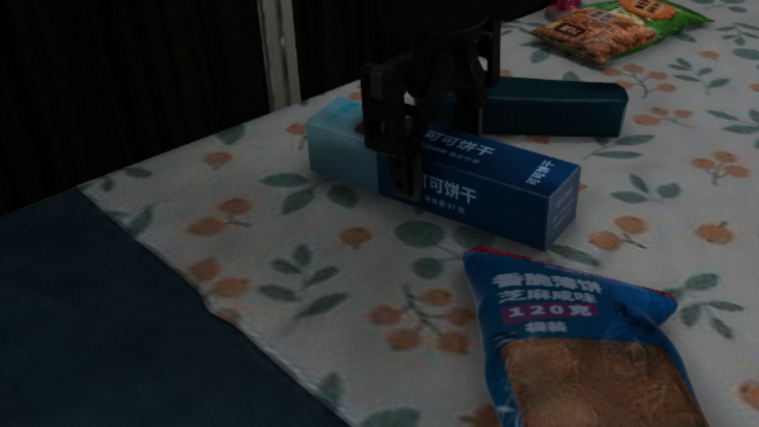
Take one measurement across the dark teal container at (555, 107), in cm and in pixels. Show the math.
Actual span: about 5.2 cm
Edges: (553, 136), (556, 79)
Span in the image = sqrt((556 - 553)^2 + (136 - 79)^2) = 57 px
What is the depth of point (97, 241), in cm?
53.6
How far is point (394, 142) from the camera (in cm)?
49.2
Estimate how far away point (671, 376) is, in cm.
39.1
